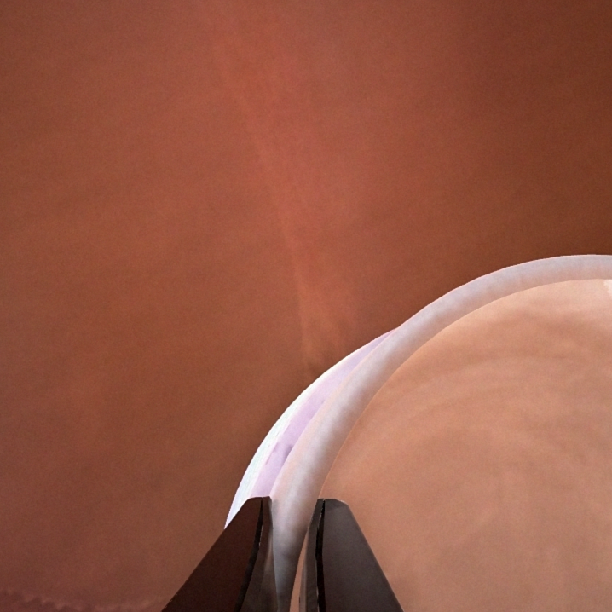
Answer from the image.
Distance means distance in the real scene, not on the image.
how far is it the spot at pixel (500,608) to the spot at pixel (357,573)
0.075 meters
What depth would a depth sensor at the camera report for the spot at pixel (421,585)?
0.126 meters
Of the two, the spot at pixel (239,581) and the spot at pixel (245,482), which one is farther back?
The spot at pixel (245,482)
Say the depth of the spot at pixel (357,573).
0.068 meters
